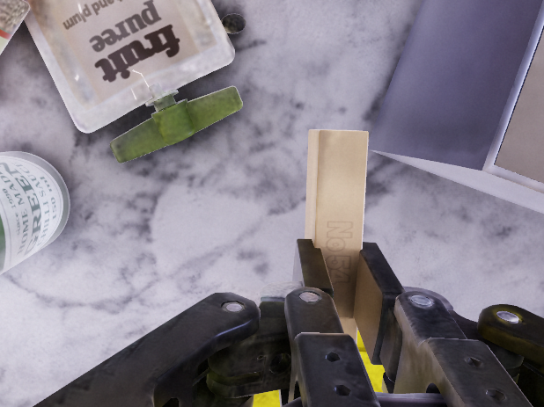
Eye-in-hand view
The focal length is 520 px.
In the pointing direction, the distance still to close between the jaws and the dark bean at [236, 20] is 9.9 centimeters.
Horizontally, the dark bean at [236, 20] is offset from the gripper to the left.
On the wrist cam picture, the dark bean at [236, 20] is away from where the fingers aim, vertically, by 7.7 centimeters up.
